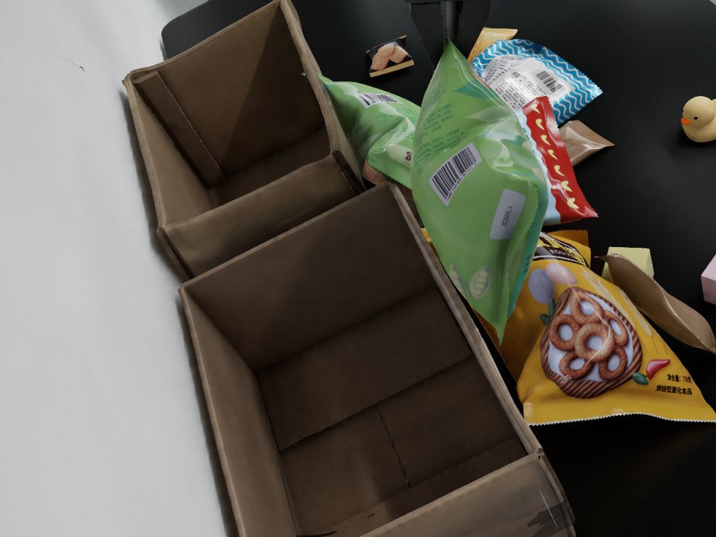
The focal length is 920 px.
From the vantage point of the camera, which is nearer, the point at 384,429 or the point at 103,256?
the point at 103,256

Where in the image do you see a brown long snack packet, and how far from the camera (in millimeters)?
(680,326), 706 millimeters

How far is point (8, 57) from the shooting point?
2.256ft

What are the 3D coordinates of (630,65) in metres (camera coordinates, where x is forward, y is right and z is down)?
(0.993, 0.293, -0.218)

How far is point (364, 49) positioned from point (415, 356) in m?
0.508

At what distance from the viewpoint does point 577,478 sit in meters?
0.716

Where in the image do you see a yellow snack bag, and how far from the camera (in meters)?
[594,330], 0.677 meters

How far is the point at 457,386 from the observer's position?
80.8 centimetres

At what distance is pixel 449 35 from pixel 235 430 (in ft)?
1.136

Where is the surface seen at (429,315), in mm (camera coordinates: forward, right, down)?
(867, 68, 44)

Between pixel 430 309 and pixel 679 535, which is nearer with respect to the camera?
pixel 679 535

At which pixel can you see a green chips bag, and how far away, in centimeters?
(494, 174), 55.1 centimeters

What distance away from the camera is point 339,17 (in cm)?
126.4

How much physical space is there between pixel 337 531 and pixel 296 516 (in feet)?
0.150

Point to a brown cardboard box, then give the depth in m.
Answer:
(389,390), 0.827 m

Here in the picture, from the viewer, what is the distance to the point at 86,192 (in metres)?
0.712

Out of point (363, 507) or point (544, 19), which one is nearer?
point (363, 507)

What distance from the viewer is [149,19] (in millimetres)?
1436

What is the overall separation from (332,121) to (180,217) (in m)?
0.179

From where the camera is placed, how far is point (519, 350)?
732mm

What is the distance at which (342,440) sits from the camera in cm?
81.6
